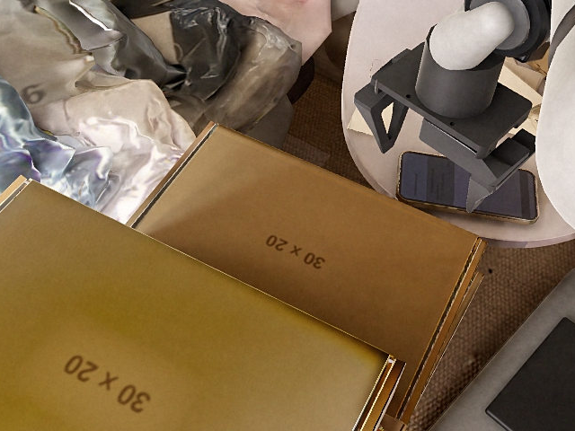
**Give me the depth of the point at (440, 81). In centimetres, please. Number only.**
50.1

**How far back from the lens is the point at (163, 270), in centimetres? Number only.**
47.1

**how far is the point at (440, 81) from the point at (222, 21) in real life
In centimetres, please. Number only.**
72.6

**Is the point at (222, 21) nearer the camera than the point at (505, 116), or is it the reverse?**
point at (505, 116)

